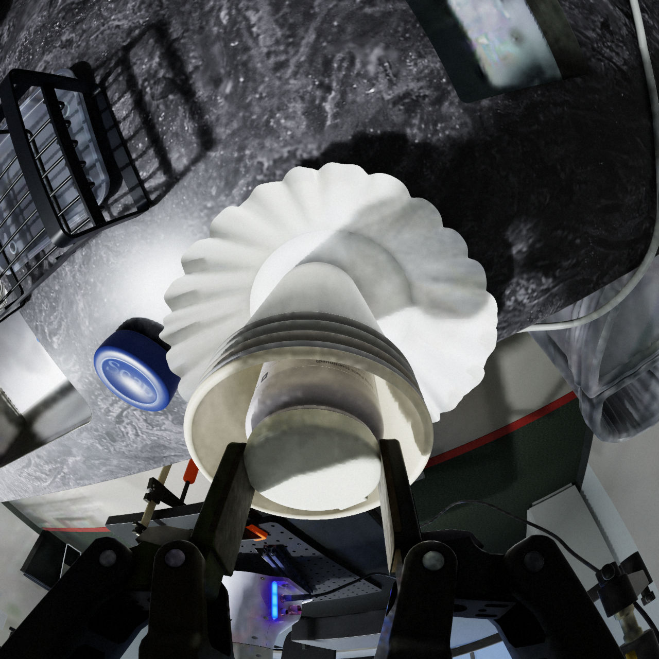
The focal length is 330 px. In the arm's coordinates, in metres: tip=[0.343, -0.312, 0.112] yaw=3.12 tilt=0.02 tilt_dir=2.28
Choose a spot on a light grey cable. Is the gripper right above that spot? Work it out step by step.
Light grey cable: pixel (655, 243)
Going straight down, the gripper lands at: (316, 364)
Error right in the picture ≈ 0.293 m
Error up in the picture ≈ 0.066 m
Picture right, in the arm's axes = (cos(yaw), sin(yaw)) = (cos(3.12), sin(3.12)) = (-1.000, 0.022)
Picture up, in the arm's axes = (-sin(yaw), cos(yaw)) = (-0.022, -1.000)
Move = error right × picture right + error up × picture up = 0.293 × (-1.000, 0.022) + 0.066 × (-0.022, -1.000) = (-0.294, -0.060) m
Goal = tip + move = (0.343, -0.312) + (-0.294, -0.060) = (0.049, -0.372) m
Length of the move = √((-0.294)² + (-0.060)²) = 0.300 m
Lined up (within 0.02 m)? 0.300 ≥ 0.02, so no
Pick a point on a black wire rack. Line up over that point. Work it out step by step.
Black wire rack: pixel (54, 180)
Going straight down, the gripper lands at: (316, 364)
Error right in the picture ≈ -0.198 m
Error up in the picture ≈ 0.105 m
Picture right, in the arm's axes = (cos(yaw), sin(yaw)) = (cos(3.12), sin(3.12)) = (-1.000, 0.022)
Picture up, in the arm's axes = (-sin(yaw), cos(yaw)) = (-0.022, -1.000)
Move = error right × picture right + error up × picture up = -0.198 × (-1.000, 0.022) + 0.105 × (-0.022, -1.000) = (0.196, -0.109) m
Goal = tip + move = (0.343, -0.312) + (0.196, -0.109) = (0.539, -0.421) m
Length of the move = √(0.196² + (-0.109)²) = 0.224 m
Lined up before moving (within 0.02 m)? 0.224 ≥ 0.02, so no
